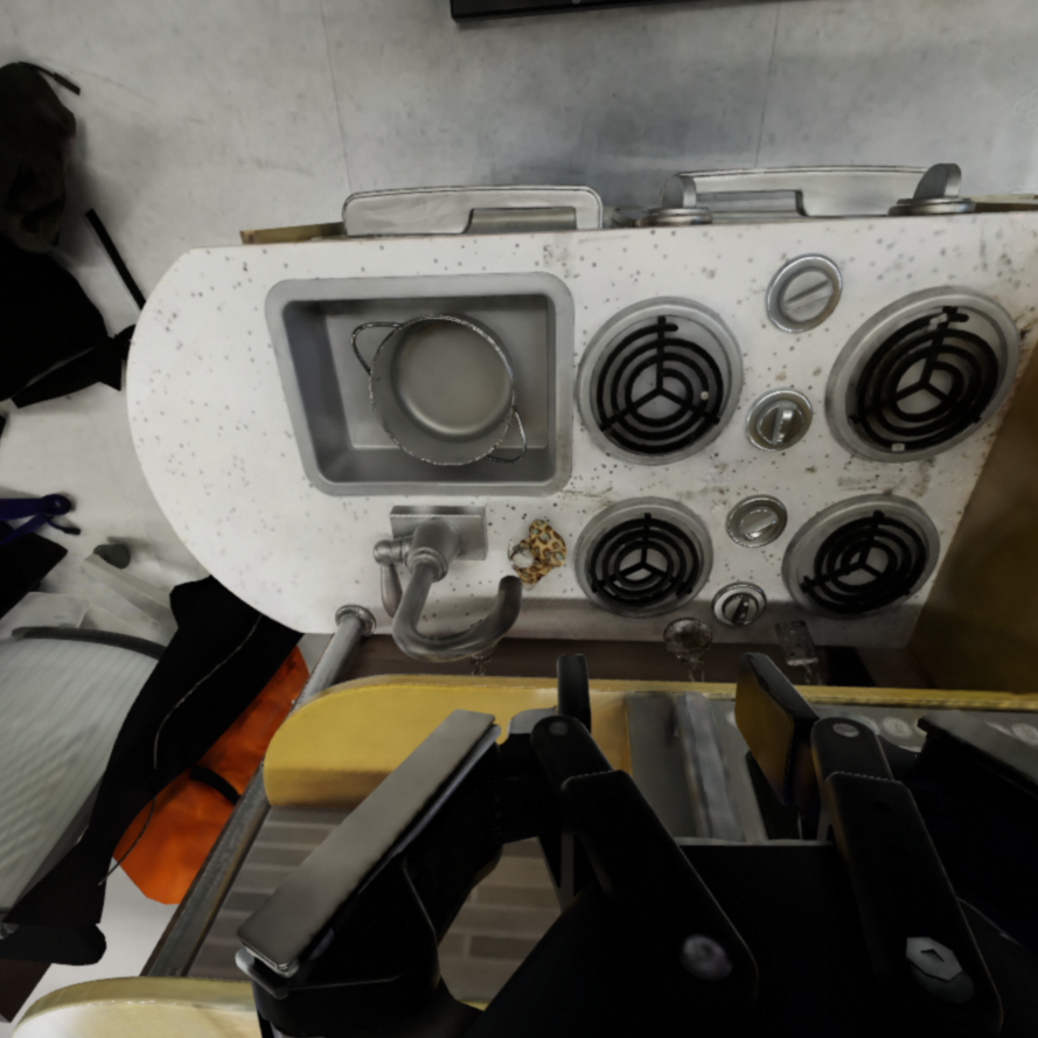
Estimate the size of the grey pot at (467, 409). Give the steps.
Actual span ≈ 13.5 cm
Edges: (428, 315), (448, 465)
Span in pixels = √((448 - 428)² + (465 - 315)²) = 151 px
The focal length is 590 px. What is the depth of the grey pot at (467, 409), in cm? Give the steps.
Distance from the camera = focal length · actual span / span in pixels = 590 · 13.5 / 151 = 52.7 cm
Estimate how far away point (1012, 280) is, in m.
0.424
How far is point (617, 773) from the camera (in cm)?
9.9
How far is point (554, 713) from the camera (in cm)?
13.7
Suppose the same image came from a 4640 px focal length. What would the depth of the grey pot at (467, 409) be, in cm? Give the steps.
Distance from the camera = focal length · actual span / span in pixels = 4640 · 13.5 / 151 = 414.8 cm
